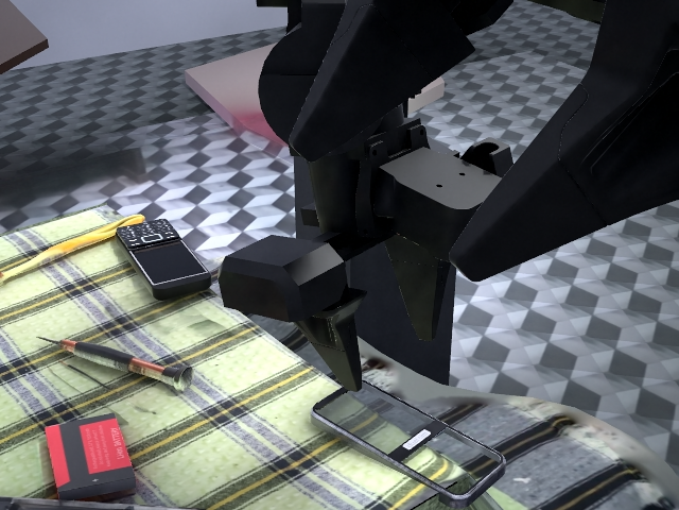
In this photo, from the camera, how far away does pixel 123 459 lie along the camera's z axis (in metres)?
0.537

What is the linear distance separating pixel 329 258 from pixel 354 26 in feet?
0.612

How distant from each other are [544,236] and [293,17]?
254mm

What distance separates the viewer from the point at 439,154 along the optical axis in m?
0.491

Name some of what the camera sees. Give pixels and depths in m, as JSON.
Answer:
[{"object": "black keypad", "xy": [157, 228], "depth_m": 0.798}, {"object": "screwdriver", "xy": [183, 375], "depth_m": 0.613}]

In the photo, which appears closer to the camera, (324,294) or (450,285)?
(324,294)

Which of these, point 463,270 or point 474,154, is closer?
point 463,270

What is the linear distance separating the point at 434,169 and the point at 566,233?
0.844 ft

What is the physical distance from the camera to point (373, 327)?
3.392ft

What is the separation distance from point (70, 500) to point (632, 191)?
1.304 feet

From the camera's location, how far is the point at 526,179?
21.1 cm

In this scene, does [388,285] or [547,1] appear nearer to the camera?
[547,1]

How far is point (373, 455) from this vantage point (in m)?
0.547

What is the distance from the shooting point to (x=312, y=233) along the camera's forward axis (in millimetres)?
1054

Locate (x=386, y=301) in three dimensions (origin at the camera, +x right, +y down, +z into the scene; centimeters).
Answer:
(5.3, 5.2, 102.6)

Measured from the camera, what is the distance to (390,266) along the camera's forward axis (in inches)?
39.66

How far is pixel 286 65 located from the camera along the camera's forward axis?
0.393 meters

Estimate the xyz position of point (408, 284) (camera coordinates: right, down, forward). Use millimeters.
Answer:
(43, 18, 567)
